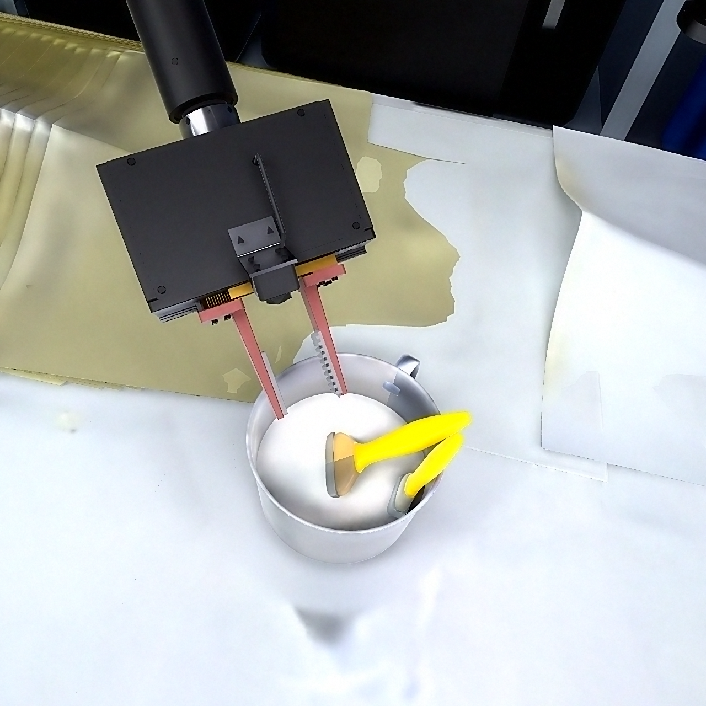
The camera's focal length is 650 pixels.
Query: Need to know the nearer one: the yellow handled brush located at (340, 453) or the white sheet located at (649, 237).
Result: The closer one is the yellow handled brush.
Query: How far back from the lens is the spot at (108, 420)?
Result: 54.2 centimeters.
Query: Could you check which is nearer to the camera, the spot at (570, 490) or the spot at (487, 185)?
Result: It looks like the spot at (570, 490) is nearer.
Query: Verify: the spot at (540, 30) has smaller depth from the camera than the spot at (455, 92).
Result: no
Query: Which is the more faraway one, the spot at (159, 89) or the spot at (11, 223)?
Result: My answer is the spot at (11, 223).
Query: What's the spatial distance between the yellow handled brush located at (340, 453) and the white sheet located at (649, 237)?
Result: 42.6 centimeters
